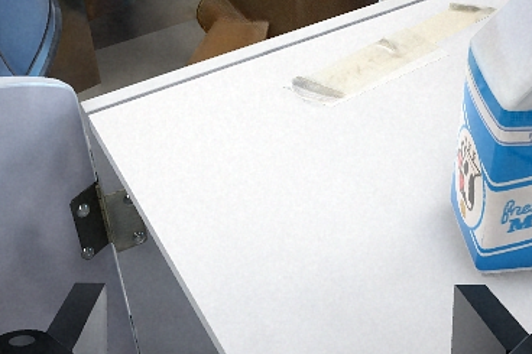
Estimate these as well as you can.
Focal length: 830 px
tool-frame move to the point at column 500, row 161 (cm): 7.5 to the right; 2.3 up; 6.8 forward
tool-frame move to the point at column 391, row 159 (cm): 5.6 to the right; 0.7 up; 15.3 forward
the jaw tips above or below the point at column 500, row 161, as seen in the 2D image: below
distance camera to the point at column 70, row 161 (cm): 40.9
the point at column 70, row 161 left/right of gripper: left
